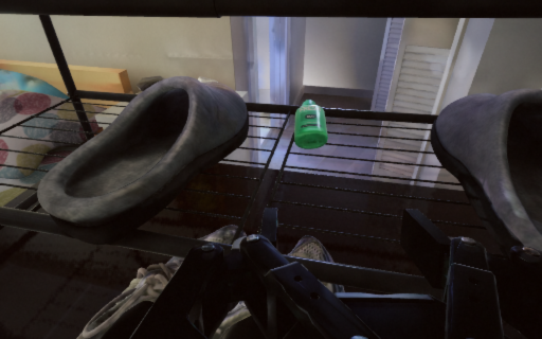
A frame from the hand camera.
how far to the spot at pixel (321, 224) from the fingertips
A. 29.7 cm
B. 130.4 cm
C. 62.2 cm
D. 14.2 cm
A
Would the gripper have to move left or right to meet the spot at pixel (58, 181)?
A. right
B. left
B
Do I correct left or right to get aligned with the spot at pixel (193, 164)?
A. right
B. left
B
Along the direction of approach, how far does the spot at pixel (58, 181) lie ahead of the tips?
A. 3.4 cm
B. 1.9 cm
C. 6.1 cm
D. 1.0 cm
C
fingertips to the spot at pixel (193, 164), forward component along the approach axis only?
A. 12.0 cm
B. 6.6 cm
A
